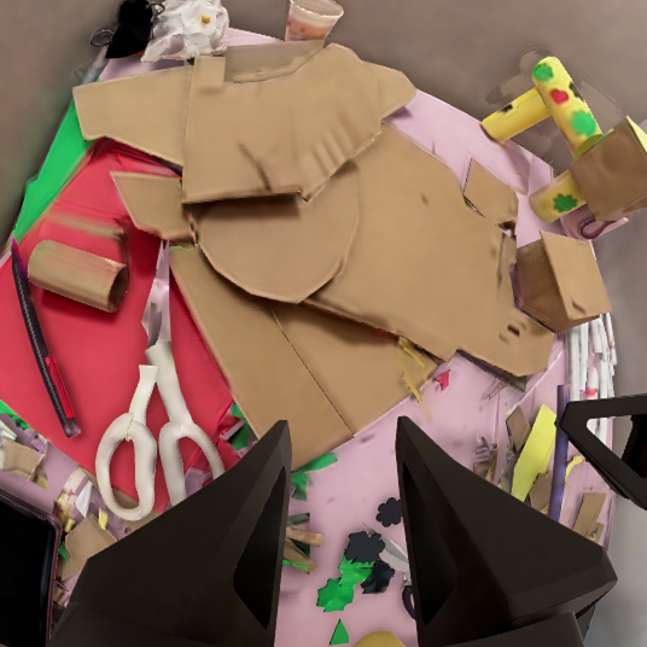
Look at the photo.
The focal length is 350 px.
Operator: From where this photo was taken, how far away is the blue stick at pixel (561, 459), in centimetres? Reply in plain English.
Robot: The camera sees the blue stick at pixel (561, 459) at a depth of 15.0 cm.
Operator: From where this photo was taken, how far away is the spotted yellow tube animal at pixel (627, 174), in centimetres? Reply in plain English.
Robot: The camera sees the spotted yellow tube animal at pixel (627, 174) at a depth of 27.0 cm.
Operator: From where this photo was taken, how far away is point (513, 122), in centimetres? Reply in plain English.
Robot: The camera sees point (513, 122) at a depth of 41.3 cm.
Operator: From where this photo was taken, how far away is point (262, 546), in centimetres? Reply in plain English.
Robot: The camera sees point (262, 546) at a depth of 8.2 cm.
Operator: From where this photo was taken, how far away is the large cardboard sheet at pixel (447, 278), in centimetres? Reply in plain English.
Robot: The camera sees the large cardboard sheet at pixel (447, 278) at a depth of 32.5 cm.
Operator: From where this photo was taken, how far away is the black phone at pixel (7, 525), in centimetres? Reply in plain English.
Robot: The camera sees the black phone at pixel (7, 525) at a depth of 14.5 cm.
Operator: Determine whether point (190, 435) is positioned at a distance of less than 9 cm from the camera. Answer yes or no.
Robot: No
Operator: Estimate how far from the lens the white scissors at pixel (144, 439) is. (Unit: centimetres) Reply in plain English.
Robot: Relative to the camera, the white scissors at pixel (144, 439) sits at a depth of 19.9 cm.
